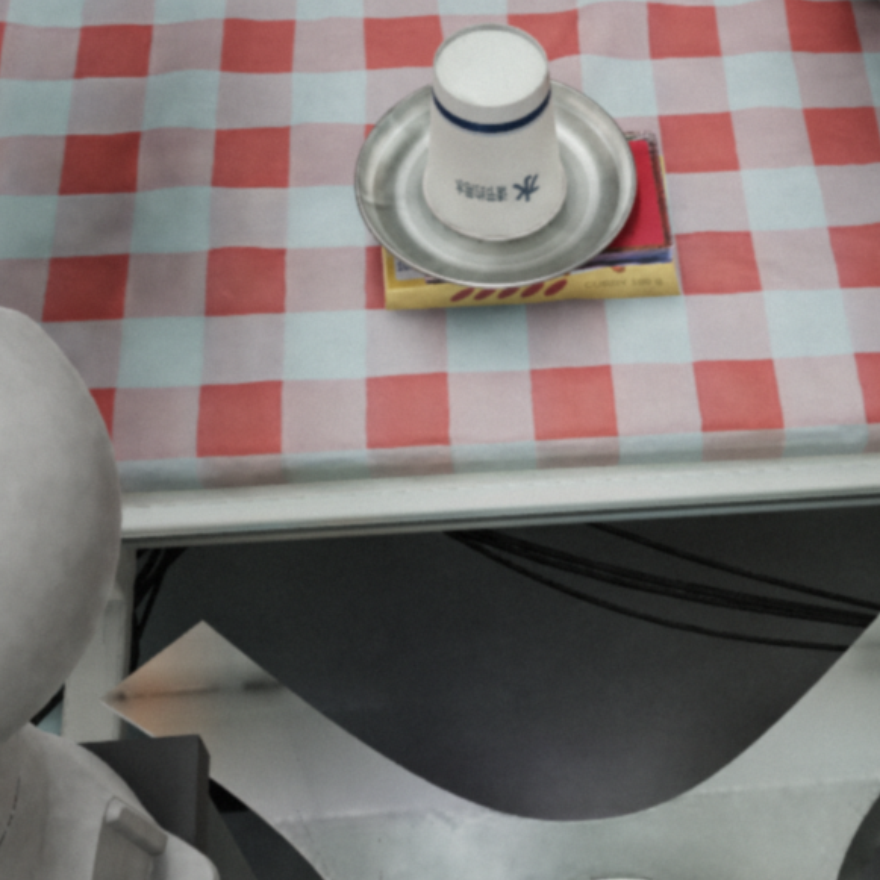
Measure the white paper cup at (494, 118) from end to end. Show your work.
Real size ≈ 10.5 cm
Endpoints: (494, 23), (494, 240)
Size in pixels = 240 - 23 = 217 px
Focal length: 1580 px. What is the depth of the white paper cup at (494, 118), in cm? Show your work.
Depth = focal length * real size / size in pixels = 1580 * 10.5 / 217 = 76.5 cm
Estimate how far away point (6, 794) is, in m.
0.49
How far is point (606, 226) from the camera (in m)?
0.78
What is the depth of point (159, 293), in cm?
79.5
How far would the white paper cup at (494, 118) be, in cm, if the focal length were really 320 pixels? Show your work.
Depth = focal length * real size / size in pixels = 320 * 10.5 / 217 = 15.5 cm
